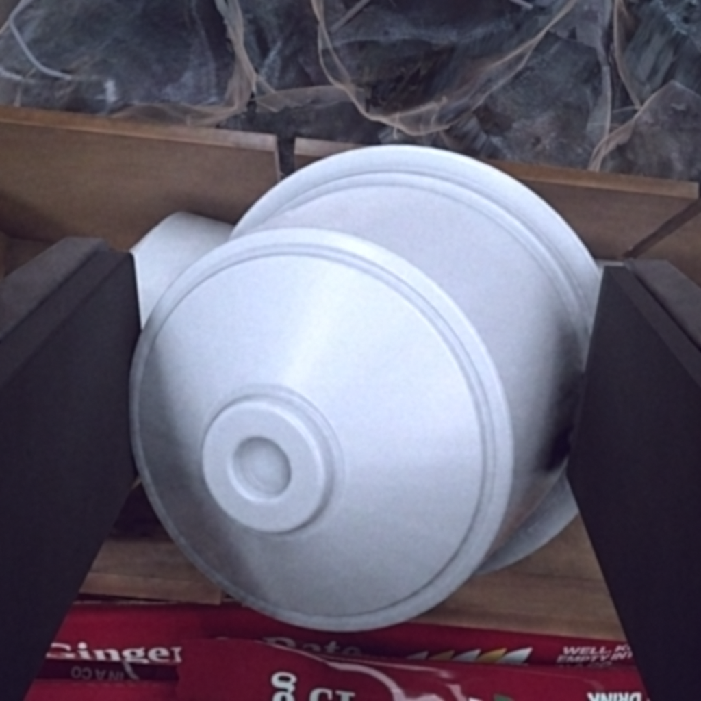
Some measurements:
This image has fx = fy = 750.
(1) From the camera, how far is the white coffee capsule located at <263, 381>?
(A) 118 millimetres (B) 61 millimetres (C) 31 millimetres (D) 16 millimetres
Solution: B
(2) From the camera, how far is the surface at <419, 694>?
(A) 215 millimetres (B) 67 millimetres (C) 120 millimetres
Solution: C
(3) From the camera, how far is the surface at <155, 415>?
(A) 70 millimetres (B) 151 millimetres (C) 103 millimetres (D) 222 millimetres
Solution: A
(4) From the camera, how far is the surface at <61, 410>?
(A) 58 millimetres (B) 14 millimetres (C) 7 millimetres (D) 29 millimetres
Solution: A
